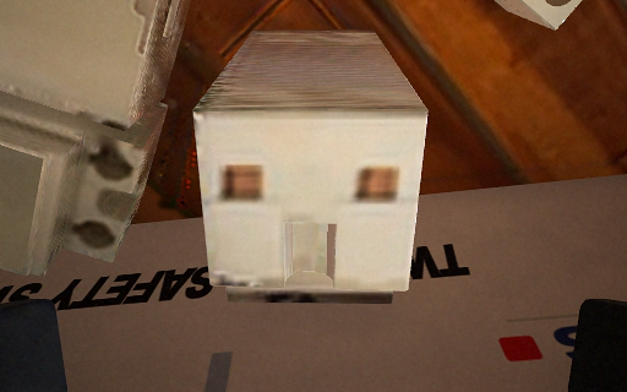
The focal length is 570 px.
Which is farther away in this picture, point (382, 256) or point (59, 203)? point (59, 203)
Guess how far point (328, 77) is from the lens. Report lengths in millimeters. 105 mm
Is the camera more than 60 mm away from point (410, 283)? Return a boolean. true
